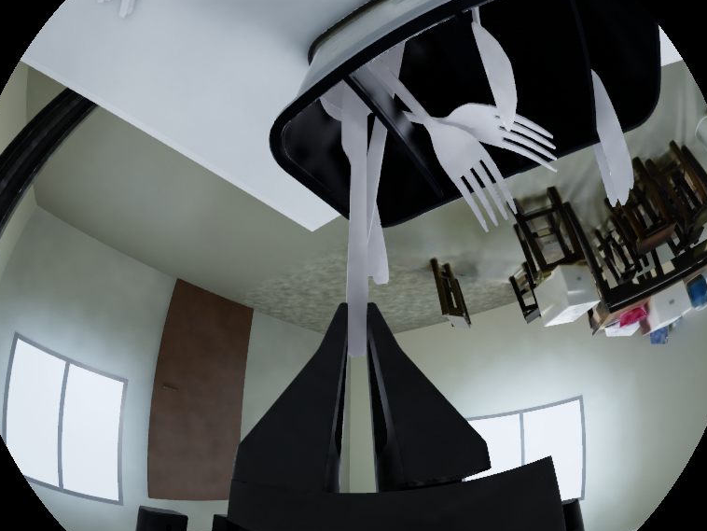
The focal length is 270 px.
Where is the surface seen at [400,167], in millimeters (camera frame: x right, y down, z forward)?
(29, -60, 155)

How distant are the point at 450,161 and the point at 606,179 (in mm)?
99

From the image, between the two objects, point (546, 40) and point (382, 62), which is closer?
point (546, 40)

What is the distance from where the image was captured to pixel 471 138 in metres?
0.103

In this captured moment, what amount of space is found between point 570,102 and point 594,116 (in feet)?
0.069

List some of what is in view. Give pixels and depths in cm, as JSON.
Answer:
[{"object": "plastic fork", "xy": [446, 146], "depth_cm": 11.4}, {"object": "plastic knife", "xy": [621, 179], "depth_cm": 7.5}, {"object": "white spoon", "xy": [506, 113], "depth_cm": 4.8}, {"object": "white plastic utensil", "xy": [383, 278], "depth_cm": 14.4}, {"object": "white fork", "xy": [476, 120], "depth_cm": 9.7}]

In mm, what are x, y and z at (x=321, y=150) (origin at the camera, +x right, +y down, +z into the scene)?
(-17, -61, 133)

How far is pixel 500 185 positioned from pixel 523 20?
93 millimetres

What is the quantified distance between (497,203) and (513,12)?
10.9 centimetres

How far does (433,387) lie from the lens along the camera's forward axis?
0.062m

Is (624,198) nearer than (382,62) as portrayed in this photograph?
Yes

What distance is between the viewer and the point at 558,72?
0.079 meters

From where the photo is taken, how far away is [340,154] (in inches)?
5.88

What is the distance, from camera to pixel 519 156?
0.099m

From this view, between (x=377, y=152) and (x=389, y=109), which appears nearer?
(x=389, y=109)

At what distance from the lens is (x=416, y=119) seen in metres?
0.125

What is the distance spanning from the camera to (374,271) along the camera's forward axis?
142mm

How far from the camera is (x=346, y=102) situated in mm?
126
